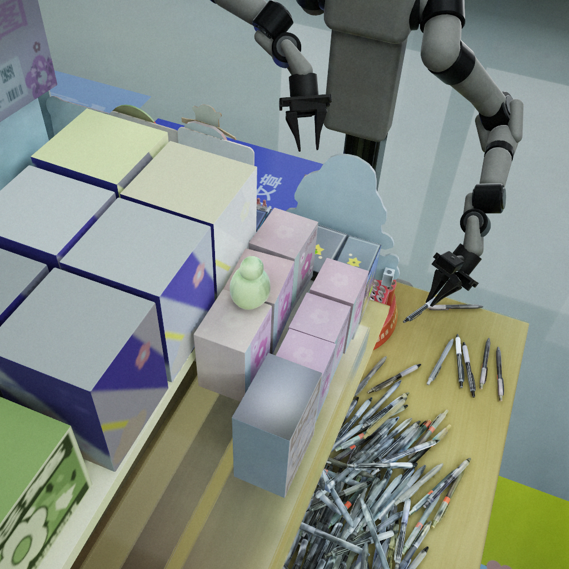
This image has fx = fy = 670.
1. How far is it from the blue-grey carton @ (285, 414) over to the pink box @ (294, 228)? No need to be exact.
Straight line: 0.3 meters.
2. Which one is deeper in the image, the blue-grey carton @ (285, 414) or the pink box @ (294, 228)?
The more distant is the pink box.
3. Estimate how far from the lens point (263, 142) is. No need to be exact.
I'd estimate 3.3 meters.
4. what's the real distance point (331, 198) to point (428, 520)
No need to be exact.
I get 0.6 meters.
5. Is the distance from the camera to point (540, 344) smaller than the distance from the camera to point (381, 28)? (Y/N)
N
